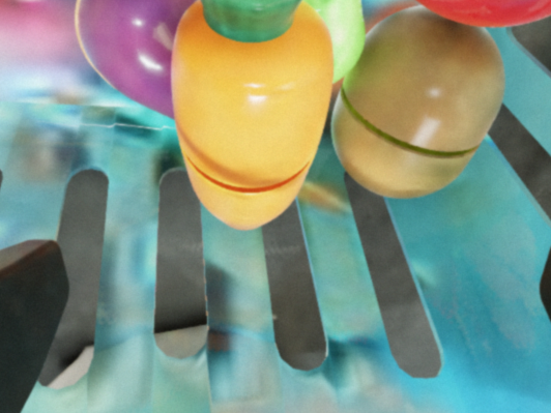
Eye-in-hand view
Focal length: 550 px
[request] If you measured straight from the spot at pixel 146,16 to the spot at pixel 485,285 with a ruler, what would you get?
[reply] 116 mm.
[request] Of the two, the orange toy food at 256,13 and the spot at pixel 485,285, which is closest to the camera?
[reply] The orange toy food at 256,13.
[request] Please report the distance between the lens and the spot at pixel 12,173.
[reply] 168 mm.
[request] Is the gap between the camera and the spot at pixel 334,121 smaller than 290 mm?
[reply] Yep.
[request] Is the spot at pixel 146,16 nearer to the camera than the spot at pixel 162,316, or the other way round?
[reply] The spot at pixel 146,16.
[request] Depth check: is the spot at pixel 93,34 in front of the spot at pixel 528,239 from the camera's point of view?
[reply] Yep.
